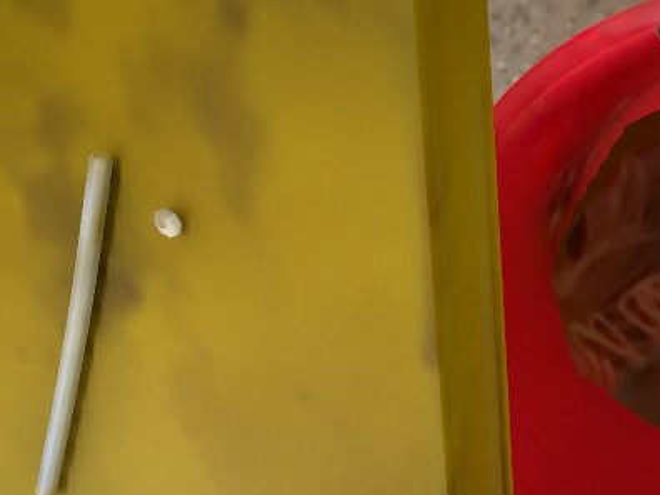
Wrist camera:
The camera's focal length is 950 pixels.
What is the true 3D distance from the short white tube at (50, 460) to pixel (577, 284)? Measure in centimeters.

35.6 centimetres

What is the true 3D distance from pixel (580, 85) to pixel (552, 214)? Measure in centimeters.

11.3 centimetres

What is the true 3D distance from pixel (622, 304) to pixel (619, 239)? Measure in centimeters.

3.3 centimetres

What is the true 3D distance from pixel (607, 457) to pixel (599, 115)? Measure in centimeters.

16.9 centimetres

How much farther from the camera is pixel (619, 239) than the short white tube at (50, 460)? Measure in centimeters.

29.8 centimetres

Which is nearer to the camera, would you say: pixel (607, 457) or pixel (580, 85)?

Pixel (580, 85)

How far away does pixel (599, 115) sit from the point where this was shot? Measure in centimeters.

46.4 centimetres

How far does pixel (577, 284) lie from the point of view of this shot? Measure in centimeters.

47.5 centimetres

